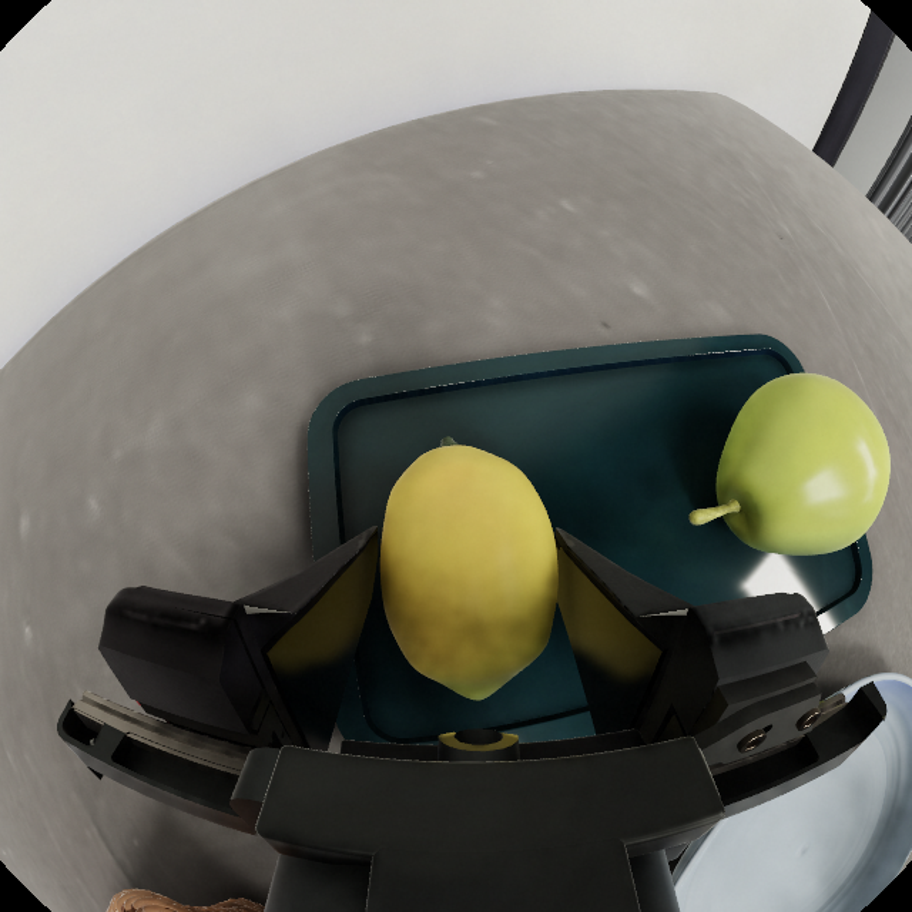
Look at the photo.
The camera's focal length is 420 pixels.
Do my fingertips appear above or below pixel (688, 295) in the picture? below
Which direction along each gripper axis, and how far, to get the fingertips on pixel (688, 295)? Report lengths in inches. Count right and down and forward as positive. (5, -4, 5)
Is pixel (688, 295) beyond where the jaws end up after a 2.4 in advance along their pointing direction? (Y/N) Y
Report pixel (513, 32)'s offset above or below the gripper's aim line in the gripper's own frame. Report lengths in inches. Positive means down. -14
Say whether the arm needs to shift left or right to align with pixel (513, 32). right
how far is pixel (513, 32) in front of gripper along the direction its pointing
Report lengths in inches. 10
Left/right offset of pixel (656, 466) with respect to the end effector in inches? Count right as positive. 3
